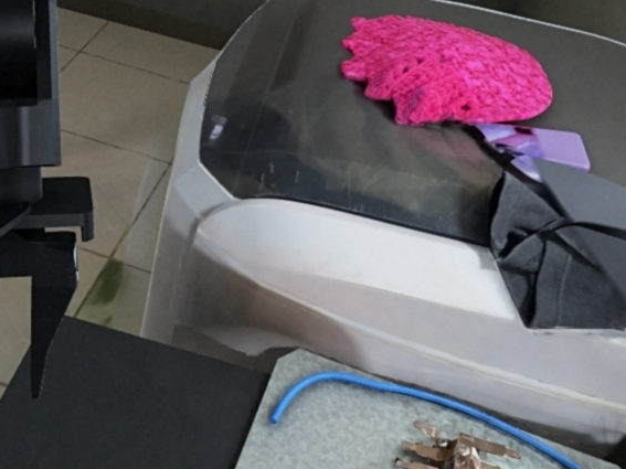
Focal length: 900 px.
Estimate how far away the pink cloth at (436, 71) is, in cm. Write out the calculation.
True size ≈ 22.0 cm
Opposite edges: (341, 64), (547, 81)
Size in the image = √((547 - 341)² + (81 - 64)²) = 207 px
Distance = focal length × true size / size in the image = 900 × 22.0 / 207 = 95.7 cm
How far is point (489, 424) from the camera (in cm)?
75.4
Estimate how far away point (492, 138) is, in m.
0.83
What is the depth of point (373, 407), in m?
0.74
